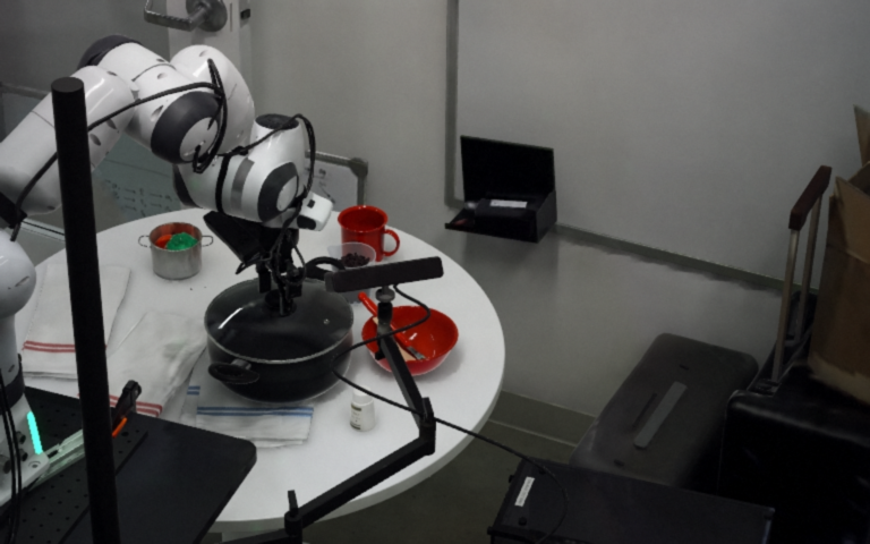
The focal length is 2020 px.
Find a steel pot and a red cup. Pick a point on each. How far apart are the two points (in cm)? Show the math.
Steel pot: at (167, 265), depth ≈ 358.6 cm
Red cup: at (368, 231), depth ≈ 359.8 cm
Offset across the image ≈ 36.3 cm
Depth offset = 359.8 - 358.6 = 1.2 cm
Straight-line distance = √(offset across the image² + depth offset²) = √(36.3² + 1.2²) = 36.3 cm
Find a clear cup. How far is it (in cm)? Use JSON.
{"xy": [341, 248], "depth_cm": 355.8}
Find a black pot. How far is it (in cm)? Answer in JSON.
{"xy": [287, 376], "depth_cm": 324.7}
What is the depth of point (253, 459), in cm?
285.0
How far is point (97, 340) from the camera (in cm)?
232.1
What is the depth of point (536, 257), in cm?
413.7
